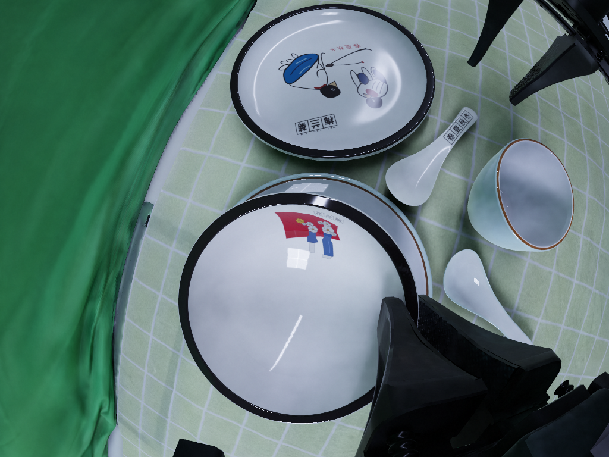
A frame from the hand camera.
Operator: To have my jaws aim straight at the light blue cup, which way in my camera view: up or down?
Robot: Up.
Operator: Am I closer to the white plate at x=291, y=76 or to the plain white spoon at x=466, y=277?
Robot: The plain white spoon.
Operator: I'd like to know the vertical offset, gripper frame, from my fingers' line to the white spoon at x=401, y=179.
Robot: 1.9 in up.
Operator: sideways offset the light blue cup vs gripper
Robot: 5.1 in to the right.
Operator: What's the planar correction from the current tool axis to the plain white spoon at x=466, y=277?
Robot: 3.3 in to the right, 0.8 in down.
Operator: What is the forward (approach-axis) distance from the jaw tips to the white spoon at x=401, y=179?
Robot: ~4.1 in.
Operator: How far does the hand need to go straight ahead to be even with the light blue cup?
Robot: ~2.9 in.
